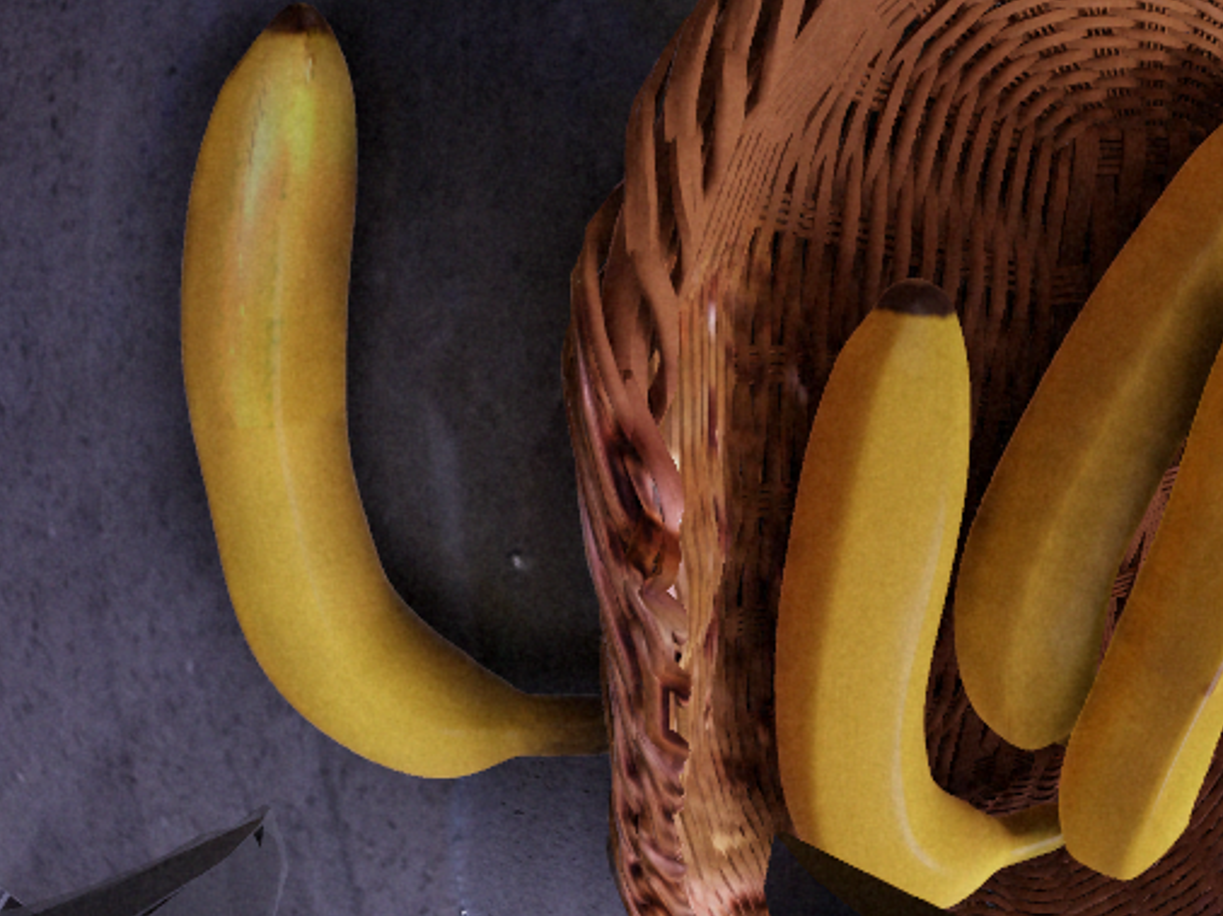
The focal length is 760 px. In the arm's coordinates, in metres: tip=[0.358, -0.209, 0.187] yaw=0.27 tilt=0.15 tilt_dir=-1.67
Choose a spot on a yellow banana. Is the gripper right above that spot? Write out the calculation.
Yellow banana: pixel (259, 201)
Where the gripper would land: (567, 495)
Gap right in the image ~ -0.059 m
Gap up in the image ~ 0.076 m
Image right, in the arm's axes = (cos(yaw), sin(yaw)) = (cos(0.27), sin(0.27)) = (0.964, 0.267)
Image up, in the arm's axes = (-sin(yaw), cos(yaw)) = (-0.267, 0.964)
Move = gap right * image right + gap up * image up = -0.059 * (0.964, 0.267) + 0.076 * (-0.267, 0.964) = (-0.077, 0.058) m
Goal = tip + move = (0.358, -0.209) + (-0.077, 0.058) = (0.281, -0.151) m
Length of the move = sqrt((-0.077)**2 + 0.058**2) = 0.096 m
Lined up (within 0.02 m)? 0.096 >= 0.02, so no
